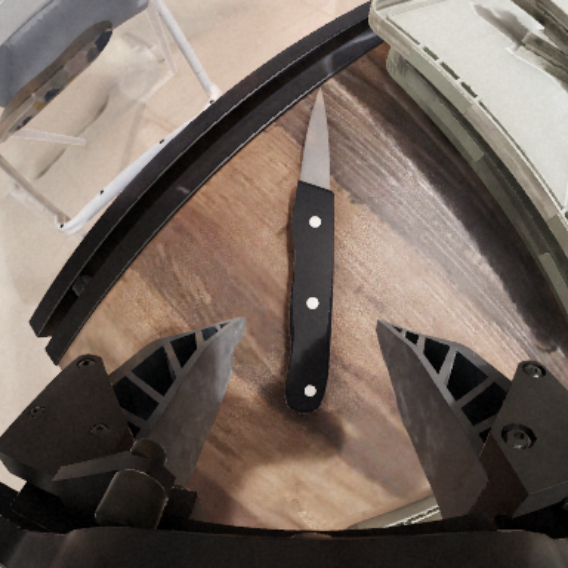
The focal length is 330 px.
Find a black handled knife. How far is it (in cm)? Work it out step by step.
Pixel: (317, 216)
Endpoints: (294, 249), (334, 251)
Apparent span = √((334 − 294)² + (251 − 249)²) = 40 px
Real span ≈ 2.0 cm
Distance from the camera = focal length × real span / apparent span = 330 × 2.0 / 40 = 16.5 cm
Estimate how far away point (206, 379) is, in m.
0.078
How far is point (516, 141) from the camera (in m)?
0.131
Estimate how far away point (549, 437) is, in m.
0.039
